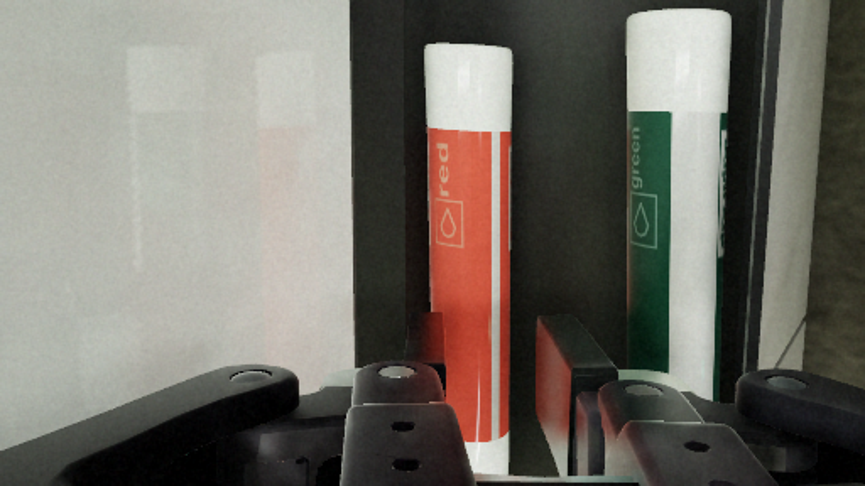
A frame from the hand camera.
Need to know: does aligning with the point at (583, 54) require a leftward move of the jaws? nope
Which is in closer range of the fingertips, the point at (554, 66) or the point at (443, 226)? point at (443, 226)
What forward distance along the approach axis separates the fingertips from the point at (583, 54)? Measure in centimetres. 0.9
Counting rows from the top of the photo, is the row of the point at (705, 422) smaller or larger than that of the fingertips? larger
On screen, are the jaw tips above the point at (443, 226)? nope
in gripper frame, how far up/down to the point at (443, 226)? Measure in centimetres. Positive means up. 2.7
